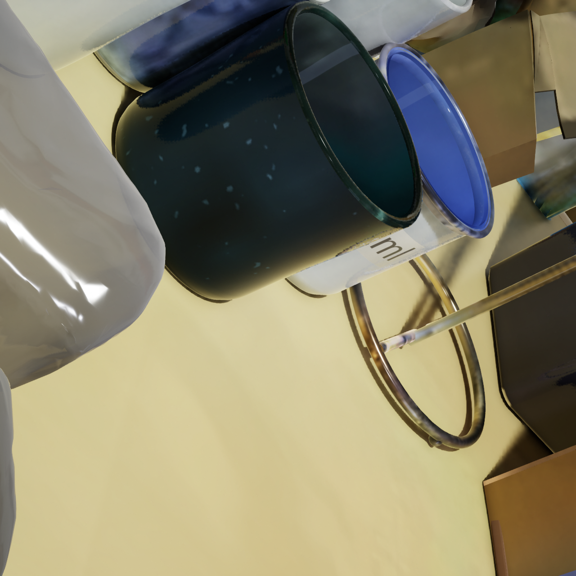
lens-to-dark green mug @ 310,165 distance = 27.6 in
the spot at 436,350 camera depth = 38.3 in
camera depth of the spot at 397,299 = 37.6 in
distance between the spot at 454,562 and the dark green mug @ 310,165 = 10.4 in
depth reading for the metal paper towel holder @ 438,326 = 36.0 in
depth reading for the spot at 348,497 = 31.7 in
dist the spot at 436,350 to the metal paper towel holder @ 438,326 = 2.4 in
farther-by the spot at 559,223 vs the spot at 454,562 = 15.7 in
